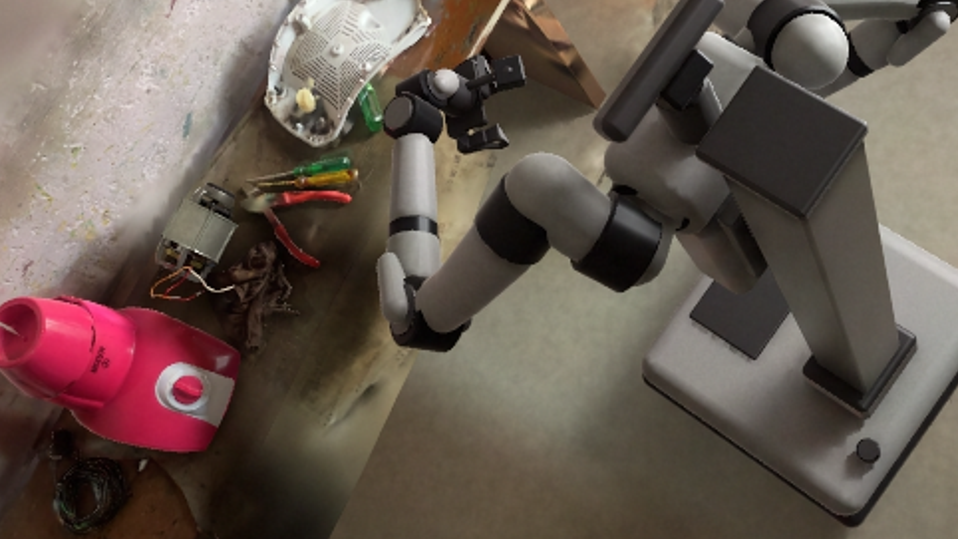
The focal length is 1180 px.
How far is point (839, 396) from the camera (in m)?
1.97
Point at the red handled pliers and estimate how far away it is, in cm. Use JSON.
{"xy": [267, 203], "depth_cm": 208.1}
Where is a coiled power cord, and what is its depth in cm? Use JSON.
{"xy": [94, 526], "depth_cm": 200.5}
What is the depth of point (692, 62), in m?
1.14
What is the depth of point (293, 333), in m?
2.01
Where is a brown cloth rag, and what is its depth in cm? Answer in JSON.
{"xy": [251, 269], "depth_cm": 201.6}
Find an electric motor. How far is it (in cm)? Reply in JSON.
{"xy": [185, 227], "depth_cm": 201.9}
